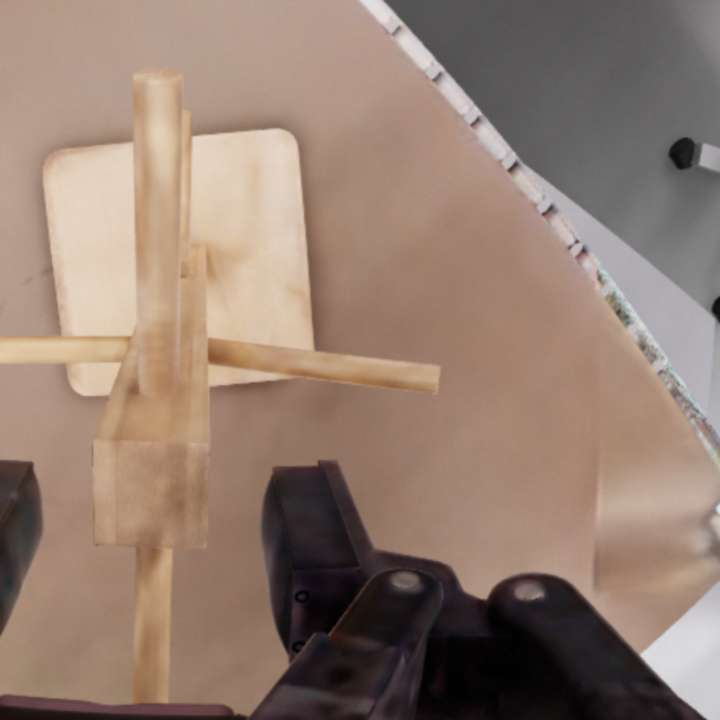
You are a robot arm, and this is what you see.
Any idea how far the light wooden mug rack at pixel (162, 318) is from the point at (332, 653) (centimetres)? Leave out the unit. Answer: 9.6
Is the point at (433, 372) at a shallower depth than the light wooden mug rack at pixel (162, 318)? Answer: No.
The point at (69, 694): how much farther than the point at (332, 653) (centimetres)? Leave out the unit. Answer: 45.8
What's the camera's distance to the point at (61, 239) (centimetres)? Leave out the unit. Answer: 44.5
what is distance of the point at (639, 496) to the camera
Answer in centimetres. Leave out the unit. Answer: 59.4
